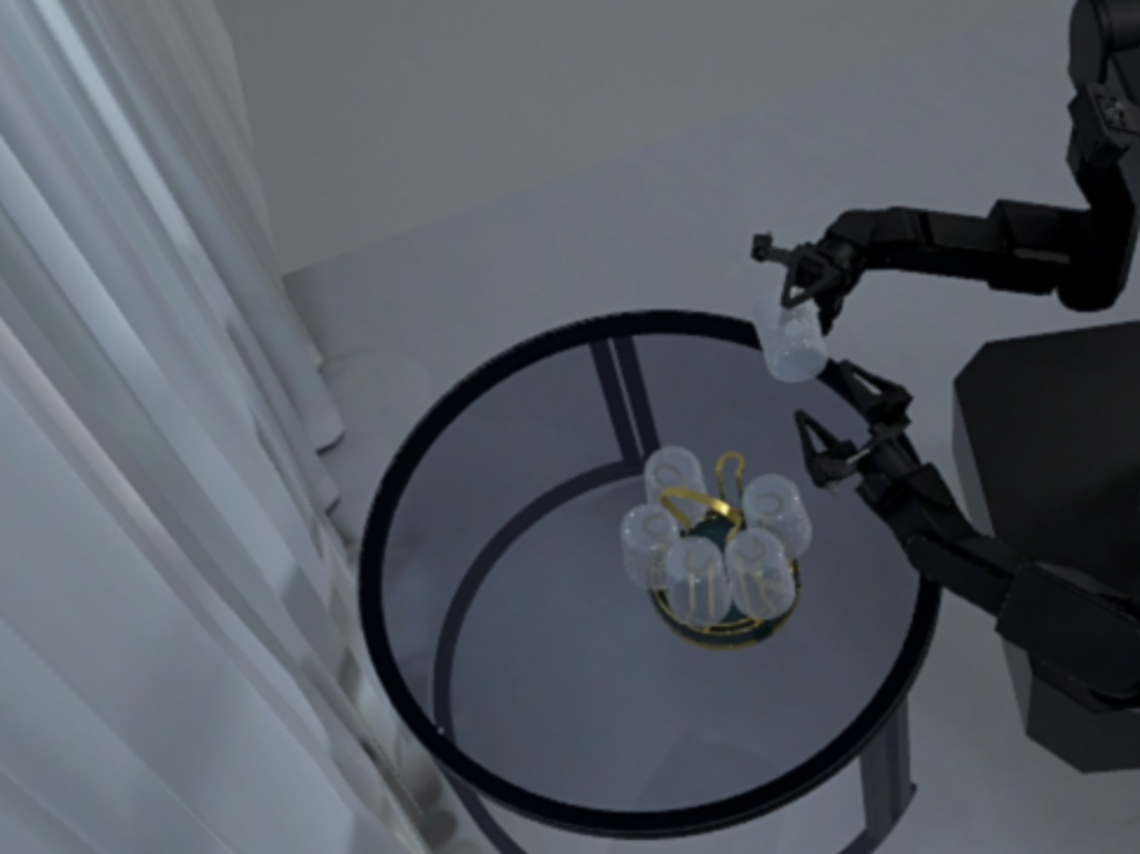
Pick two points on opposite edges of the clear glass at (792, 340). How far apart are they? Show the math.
Physical size: about 11.7 cm
Endpoints: (776, 289), (805, 379)
Size in the image = sqrt((805 - 776)^2 + (379 - 289)^2) = 95 px
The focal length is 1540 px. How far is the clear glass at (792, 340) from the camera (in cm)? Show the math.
Distance from the camera = focal length * physical size / size in the image = 1540 * 11.7 / 95 = 189.7 cm
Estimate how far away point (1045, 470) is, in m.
2.223
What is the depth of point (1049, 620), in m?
1.561
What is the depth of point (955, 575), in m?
1.689
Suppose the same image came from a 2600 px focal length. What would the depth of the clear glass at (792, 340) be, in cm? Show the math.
Distance from the camera = focal length * physical size / size in the image = 2600 * 11.7 / 95 = 320.2 cm
